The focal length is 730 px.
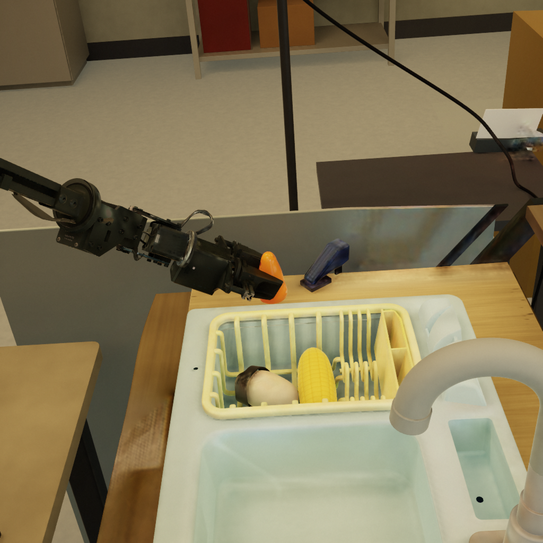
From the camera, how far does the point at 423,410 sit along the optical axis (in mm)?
373

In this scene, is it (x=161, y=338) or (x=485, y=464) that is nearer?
(x=485, y=464)

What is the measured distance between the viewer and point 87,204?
64.4 cm

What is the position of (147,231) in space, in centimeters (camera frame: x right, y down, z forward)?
(-12.9, -4.2, 75.9)

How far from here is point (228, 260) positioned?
0.754 meters

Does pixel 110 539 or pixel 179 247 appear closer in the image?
pixel 110 539

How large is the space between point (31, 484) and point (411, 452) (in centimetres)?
39.6

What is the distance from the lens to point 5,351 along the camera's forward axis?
0.913 m

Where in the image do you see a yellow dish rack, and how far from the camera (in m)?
[388, 343], 0.633 m

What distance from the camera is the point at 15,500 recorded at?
717 mm

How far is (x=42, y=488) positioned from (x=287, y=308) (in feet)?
1.005

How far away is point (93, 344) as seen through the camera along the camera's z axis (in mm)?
913

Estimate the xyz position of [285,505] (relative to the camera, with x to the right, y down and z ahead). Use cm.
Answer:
(1.1, 18.6, 57.8)

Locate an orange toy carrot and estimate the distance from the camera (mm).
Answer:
(269, 259), 768 mm

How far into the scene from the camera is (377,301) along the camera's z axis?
0.696 meters

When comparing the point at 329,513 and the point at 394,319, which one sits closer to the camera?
the point at 329,513

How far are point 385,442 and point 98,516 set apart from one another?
59.3cm

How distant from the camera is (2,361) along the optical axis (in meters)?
0.897

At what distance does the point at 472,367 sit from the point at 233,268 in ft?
1.517
